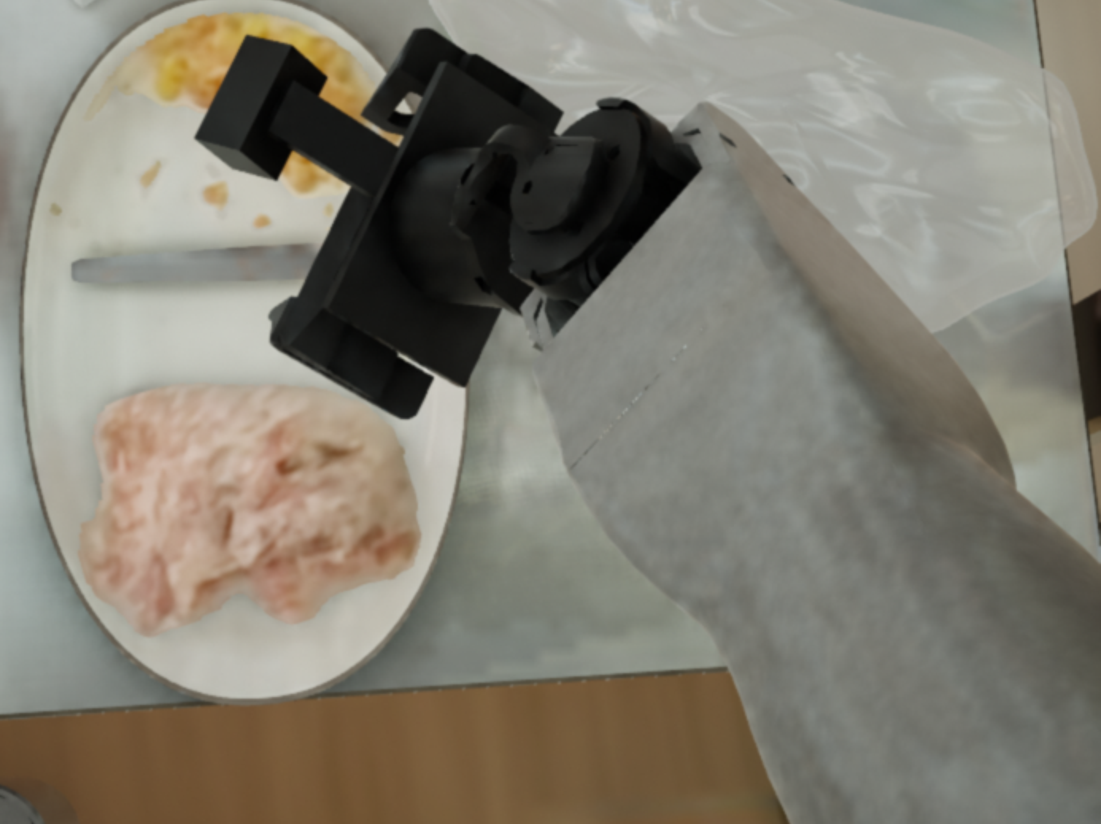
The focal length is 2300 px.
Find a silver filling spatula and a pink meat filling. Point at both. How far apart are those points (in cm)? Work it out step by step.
Silver filling spatula: at (270, 257), depth: about 103.9 cm
Pink meat filling: at (289, 496), depth: about 100.6 cm
Offset in the image plane: about 10.5 cm
Depth offset = 103.9 - 100.6 = 3.3 cm
Total distance = sqrt(offset in the image plane^2 + depth offset^2) = sqrt(10.5^2 + 3.3^2) = 11.0 cm
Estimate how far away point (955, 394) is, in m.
0.647
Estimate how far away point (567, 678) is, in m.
1.029
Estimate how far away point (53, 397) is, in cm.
101.4
